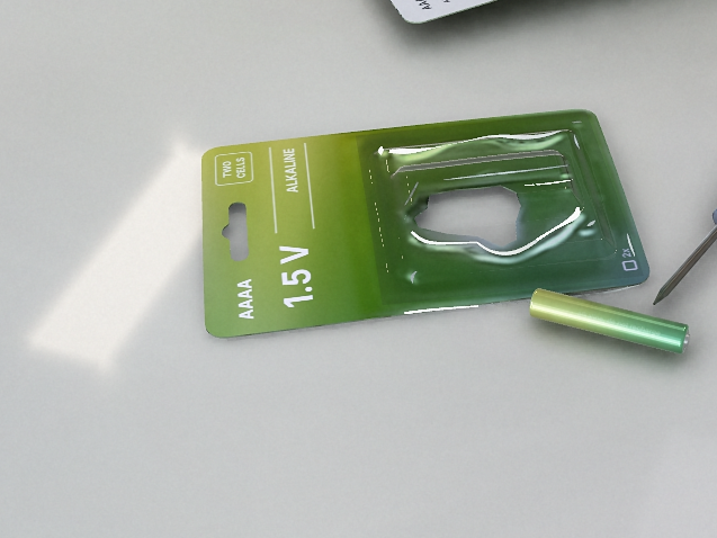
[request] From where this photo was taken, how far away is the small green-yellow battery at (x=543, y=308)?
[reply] 395mm.
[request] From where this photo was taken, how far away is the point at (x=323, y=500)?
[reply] 361mm.
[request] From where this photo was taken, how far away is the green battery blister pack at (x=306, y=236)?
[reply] 428mm.
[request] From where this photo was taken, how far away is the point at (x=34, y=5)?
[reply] 532mm.
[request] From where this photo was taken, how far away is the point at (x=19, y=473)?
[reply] 373mm.
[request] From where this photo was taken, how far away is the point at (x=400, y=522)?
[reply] 354mm.
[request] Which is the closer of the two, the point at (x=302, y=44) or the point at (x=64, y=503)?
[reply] The point at (x=64, y=503).
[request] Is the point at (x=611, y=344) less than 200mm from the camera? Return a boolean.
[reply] False
